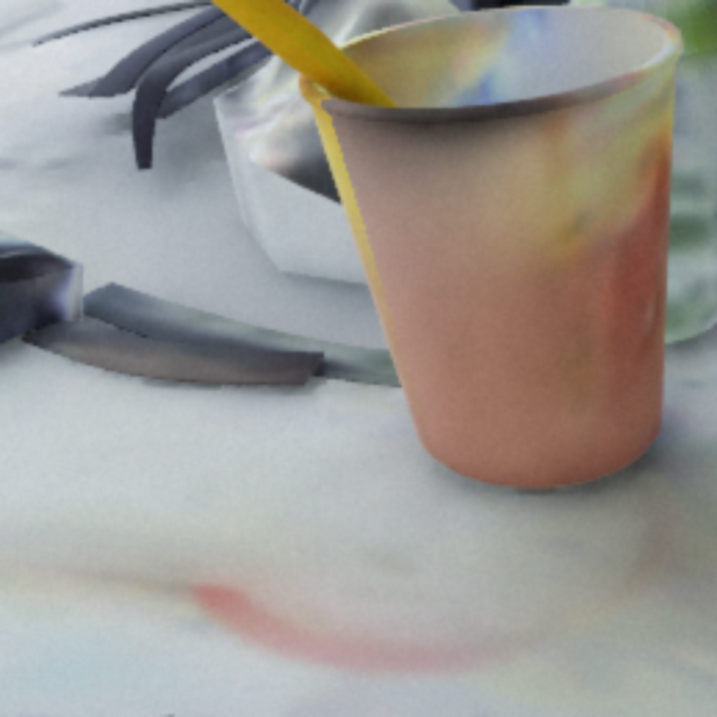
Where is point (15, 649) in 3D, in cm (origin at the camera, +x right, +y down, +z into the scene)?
(-10.6, 8.9, 37.5)

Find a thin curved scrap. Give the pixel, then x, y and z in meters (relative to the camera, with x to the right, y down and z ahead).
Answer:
(139, 322), at (-0.101, -0.017, 0.575)

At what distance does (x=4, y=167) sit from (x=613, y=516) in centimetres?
55.4

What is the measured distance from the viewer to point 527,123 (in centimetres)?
35.3

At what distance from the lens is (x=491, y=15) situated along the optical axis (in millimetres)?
447

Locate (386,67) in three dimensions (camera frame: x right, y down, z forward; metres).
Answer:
(0.009, -0.099, 0.443)

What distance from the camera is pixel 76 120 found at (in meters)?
0.907

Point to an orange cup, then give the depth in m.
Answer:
[502, 120], 0.352 m

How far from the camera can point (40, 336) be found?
574 millimetres

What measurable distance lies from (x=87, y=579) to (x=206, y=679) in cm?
7.0

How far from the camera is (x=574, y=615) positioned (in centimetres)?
36.5

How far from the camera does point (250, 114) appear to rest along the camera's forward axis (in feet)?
2.042

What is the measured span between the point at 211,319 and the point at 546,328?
0.716 feet

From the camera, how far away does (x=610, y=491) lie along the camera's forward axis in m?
0.420

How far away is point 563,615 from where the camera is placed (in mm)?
366
